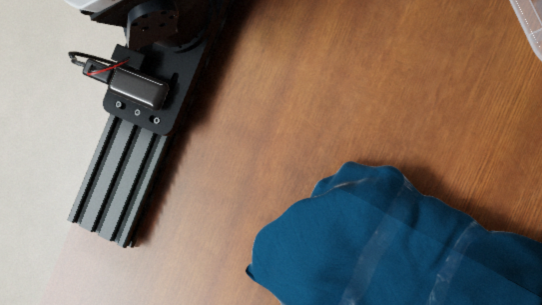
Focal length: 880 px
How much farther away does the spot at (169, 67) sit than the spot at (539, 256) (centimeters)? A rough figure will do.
Around 12 centimetres.

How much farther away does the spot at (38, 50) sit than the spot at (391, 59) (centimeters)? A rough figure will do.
Around 99 centimetres.

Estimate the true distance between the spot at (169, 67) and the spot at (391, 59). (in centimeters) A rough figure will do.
Around 18 centimetres.

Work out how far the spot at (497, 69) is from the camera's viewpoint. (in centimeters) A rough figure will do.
Around 67 centimetres.

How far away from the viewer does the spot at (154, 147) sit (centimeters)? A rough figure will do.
Around 74 centimetres.

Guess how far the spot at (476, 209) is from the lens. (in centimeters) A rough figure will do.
Around 66 centimetres.

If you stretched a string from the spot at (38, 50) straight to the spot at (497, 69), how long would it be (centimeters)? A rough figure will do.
Around 120 centimetres.

